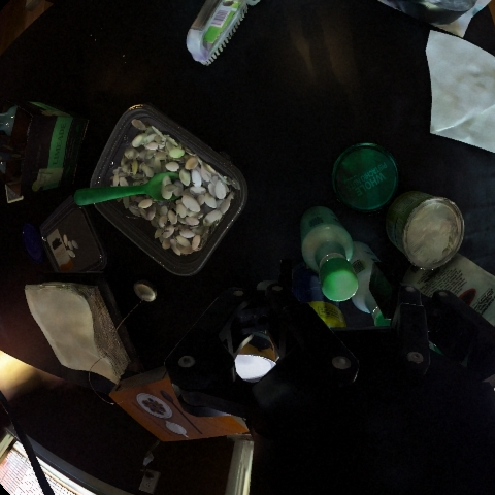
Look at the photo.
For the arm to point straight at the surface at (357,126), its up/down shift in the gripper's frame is 116 millimetres up.
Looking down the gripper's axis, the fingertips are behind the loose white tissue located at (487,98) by 143 millimetres.
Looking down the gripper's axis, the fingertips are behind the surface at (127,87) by 162 millimetres.
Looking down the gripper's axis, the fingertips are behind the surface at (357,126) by 155 millimetres.
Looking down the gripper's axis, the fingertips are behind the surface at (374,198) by 147 millimetres.
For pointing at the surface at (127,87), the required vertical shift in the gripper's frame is up.
